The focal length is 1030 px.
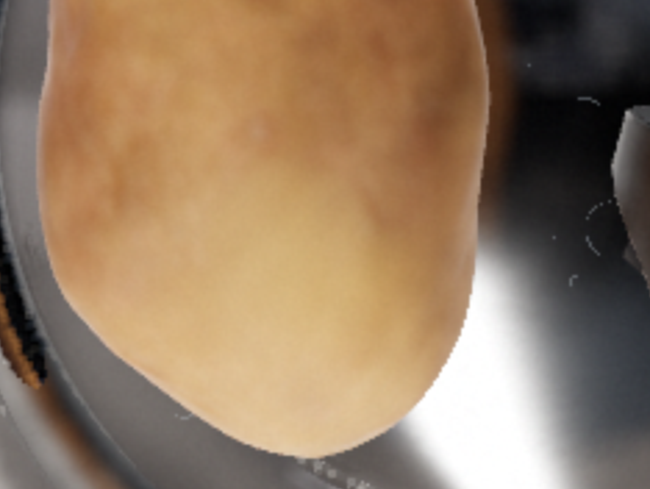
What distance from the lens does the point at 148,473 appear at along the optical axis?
19.6 centimetres

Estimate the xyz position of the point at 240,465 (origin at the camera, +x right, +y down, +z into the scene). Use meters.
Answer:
(-0.015, 0.039, 0.192)

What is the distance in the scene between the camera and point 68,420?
7.68 inches

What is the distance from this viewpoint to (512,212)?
0.546 feet

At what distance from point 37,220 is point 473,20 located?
96 millimetres

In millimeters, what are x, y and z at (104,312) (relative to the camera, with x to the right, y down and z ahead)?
(-28, 9, 132)

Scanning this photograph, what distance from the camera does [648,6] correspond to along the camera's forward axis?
155 mm

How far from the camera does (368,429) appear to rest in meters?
0.143

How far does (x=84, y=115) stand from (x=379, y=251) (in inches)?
1.54

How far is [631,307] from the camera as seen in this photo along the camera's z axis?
0.546 feet

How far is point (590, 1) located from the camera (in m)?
0.157

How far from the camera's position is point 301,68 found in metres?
0.117

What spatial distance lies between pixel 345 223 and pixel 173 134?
0.074 ft
